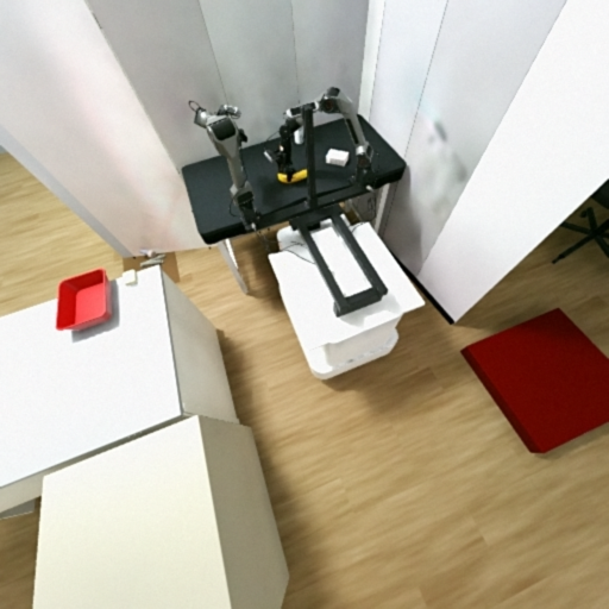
point (105,256)-point (443,43) closer to camera: Point (443,43)
point (302,424)-the red basket located at (95,299) closer to camera: The red basket located at (95,299)
point (186,198)-point (14,469) closer to camera: Point (14,469)
